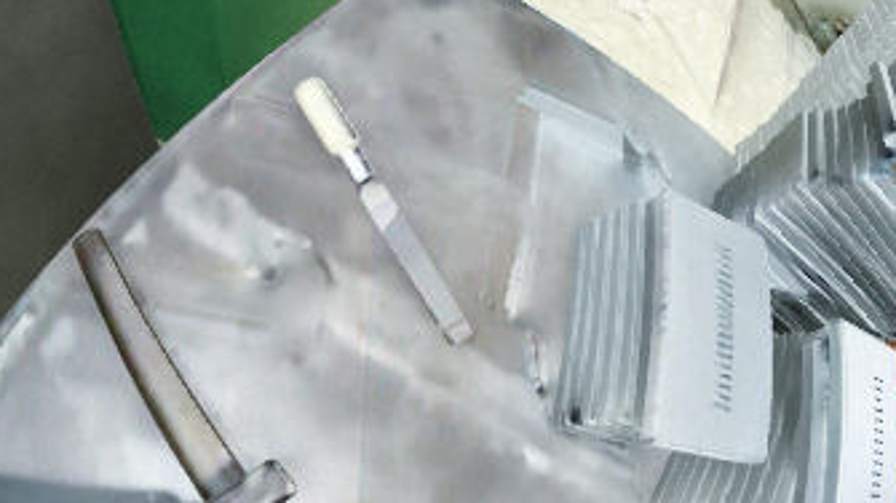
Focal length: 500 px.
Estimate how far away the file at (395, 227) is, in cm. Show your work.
Real size ≈ 23.6 cm
Edge pixels: (303, 80), (465, 338)
Apparent size = √((465 - 303)² + (338 - 80)²) = 305 px
Depth = focal length · real size / apparent size = 500 · 23.6 / 305 = 38.7 cm
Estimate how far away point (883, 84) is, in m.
0.220
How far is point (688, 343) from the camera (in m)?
0.260
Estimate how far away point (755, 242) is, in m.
0.305
